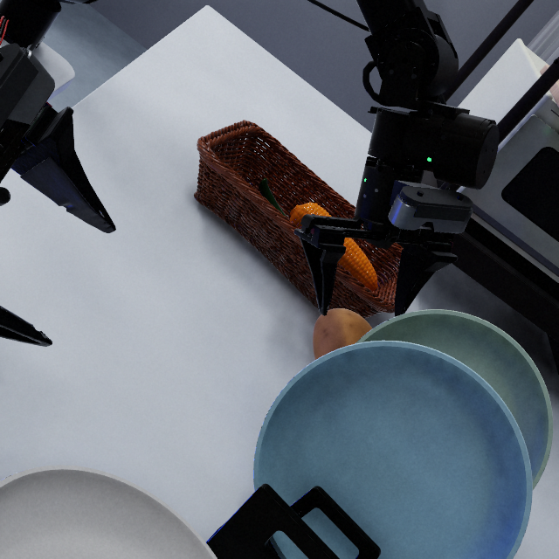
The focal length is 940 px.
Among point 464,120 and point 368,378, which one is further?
point 464,120

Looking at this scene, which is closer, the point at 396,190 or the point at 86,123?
the point at 396,190

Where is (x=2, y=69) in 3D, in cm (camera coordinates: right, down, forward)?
(-14.8, -11.2, 50.2)

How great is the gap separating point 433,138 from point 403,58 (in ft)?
0.255

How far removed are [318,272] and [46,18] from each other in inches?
17.70

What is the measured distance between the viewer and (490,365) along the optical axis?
821 millimetres

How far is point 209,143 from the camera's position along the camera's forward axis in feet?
3.412

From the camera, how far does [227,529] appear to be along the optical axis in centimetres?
65.4

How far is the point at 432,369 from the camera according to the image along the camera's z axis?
689 mm

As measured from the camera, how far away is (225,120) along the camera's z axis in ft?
4.321

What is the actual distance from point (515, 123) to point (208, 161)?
1.252 ft

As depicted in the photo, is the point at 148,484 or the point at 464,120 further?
the point at 464,120

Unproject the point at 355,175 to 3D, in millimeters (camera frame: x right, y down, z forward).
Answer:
(122, -167, 1496)

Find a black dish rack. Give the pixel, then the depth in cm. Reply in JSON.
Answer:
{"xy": [255, 531], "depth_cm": 64.5}

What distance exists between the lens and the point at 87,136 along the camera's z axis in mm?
1023

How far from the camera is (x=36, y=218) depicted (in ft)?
2.776

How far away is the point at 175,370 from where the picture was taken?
2.654 feet

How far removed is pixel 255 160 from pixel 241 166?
2.0 centimetres
